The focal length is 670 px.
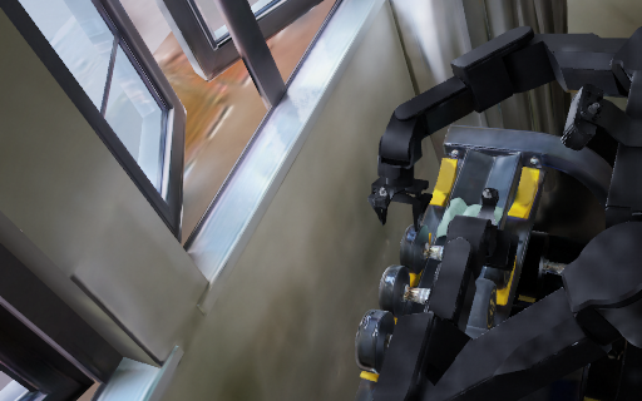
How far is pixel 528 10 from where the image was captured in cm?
186.4

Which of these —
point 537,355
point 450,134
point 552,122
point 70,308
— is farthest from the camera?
point 552,122

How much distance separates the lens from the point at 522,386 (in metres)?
0.865

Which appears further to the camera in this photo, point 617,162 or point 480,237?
point 480,237

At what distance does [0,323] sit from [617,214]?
2.918 ft

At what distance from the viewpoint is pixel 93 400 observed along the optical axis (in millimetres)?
1142

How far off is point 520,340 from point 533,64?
64.8 cm

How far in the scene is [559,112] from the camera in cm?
220.3

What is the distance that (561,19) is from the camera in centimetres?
203.2

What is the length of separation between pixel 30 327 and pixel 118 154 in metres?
0.325

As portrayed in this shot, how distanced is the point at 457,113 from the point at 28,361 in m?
0.900

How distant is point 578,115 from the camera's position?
874mm

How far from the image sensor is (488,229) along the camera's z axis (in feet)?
3.641

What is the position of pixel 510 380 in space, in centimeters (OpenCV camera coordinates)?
(24.5, 23.2, 85.9)

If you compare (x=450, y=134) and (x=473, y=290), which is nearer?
(x=473, y=290)

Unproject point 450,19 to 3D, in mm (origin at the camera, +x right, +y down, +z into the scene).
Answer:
(335, -468, 1721)

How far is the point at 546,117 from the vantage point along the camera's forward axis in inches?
84.94
